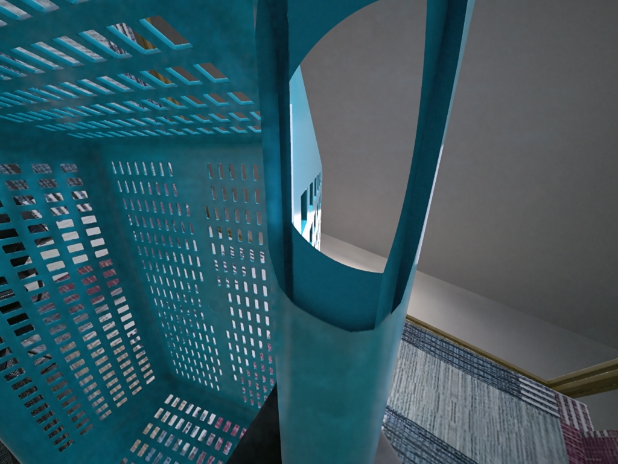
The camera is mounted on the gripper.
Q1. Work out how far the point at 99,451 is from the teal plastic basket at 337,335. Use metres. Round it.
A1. Roughly 0.35 m.

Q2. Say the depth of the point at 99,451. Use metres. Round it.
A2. About 0.20 m from the camera.

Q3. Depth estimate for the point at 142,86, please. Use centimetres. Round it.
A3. Around 7 cm.

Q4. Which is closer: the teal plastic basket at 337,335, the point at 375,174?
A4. It looks like the teal plastic basket at 337,335 is nearer.

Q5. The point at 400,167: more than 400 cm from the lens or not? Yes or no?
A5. No

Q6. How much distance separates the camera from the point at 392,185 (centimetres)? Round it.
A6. Estimated at 181 cm.

